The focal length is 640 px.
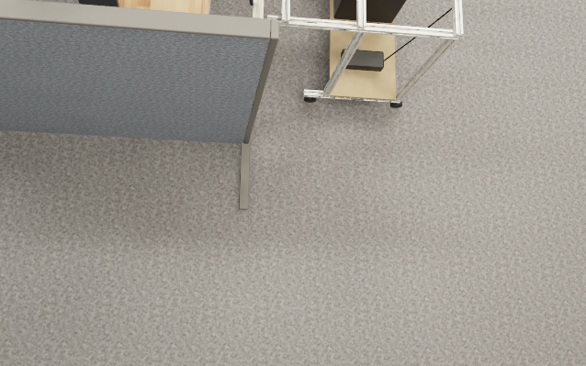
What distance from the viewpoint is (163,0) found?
5.087ft

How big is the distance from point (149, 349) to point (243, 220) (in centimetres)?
48.4

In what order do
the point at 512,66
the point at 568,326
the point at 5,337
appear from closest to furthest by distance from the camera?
1. the point at 5,337
2. the point at 568,326
3. the point at 512,66

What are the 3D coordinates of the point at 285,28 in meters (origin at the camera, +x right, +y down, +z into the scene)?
(-0.028, -0.540, 2.233)

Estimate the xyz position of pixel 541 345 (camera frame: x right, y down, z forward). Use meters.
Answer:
(0.808, 0.529, 2.129)

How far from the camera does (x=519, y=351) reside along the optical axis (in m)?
2.114

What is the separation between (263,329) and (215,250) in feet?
0.939

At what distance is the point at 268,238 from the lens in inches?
81.59

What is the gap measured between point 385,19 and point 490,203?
72.1 cm

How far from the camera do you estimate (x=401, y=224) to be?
2.147 m

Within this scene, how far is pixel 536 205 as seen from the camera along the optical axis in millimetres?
2230

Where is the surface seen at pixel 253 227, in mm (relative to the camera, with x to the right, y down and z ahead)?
(-129, 141, 2073)

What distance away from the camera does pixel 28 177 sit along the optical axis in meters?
2.003

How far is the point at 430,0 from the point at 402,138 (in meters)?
0.544

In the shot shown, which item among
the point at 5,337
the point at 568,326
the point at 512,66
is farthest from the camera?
the point at 512,66

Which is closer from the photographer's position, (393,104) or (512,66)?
(393,104)

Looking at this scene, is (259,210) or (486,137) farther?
(486,137)

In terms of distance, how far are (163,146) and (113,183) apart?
0.647 ft

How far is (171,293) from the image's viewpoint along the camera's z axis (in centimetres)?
199.4

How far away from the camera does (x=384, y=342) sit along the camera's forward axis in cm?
205.7

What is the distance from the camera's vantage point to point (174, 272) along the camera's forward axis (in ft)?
6.587

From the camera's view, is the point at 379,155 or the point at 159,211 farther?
the point at 379,155

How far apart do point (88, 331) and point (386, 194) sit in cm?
103.4
